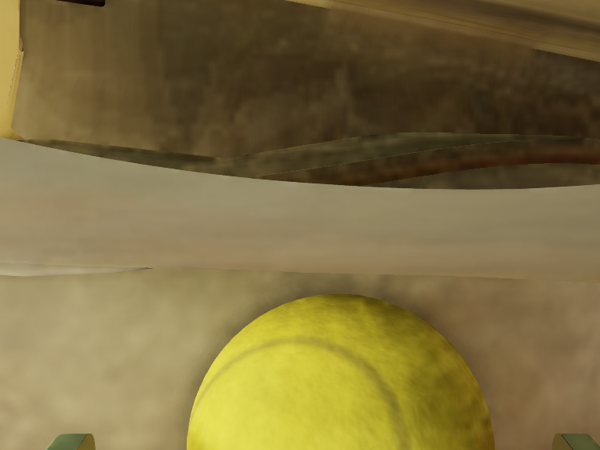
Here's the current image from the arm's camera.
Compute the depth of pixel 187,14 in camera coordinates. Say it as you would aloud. Fifty-one centimetres
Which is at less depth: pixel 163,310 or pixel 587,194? Pixel 587,194
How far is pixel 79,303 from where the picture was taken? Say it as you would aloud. Fifteen centimetres
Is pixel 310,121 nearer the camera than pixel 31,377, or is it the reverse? Pixel 31,377
